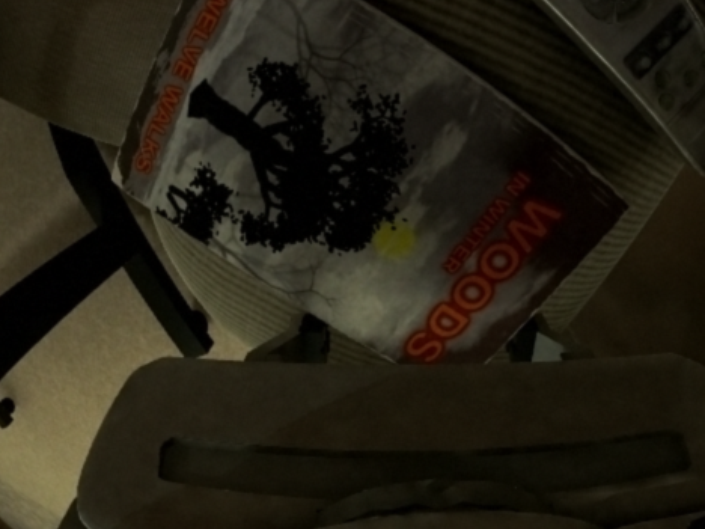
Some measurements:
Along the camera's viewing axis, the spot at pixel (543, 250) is 6 in out.
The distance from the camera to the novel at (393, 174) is 6 in.
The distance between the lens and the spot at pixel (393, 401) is 5 in.
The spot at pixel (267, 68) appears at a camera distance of 5 in.
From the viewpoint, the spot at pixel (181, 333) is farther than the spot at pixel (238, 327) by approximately 27 in.
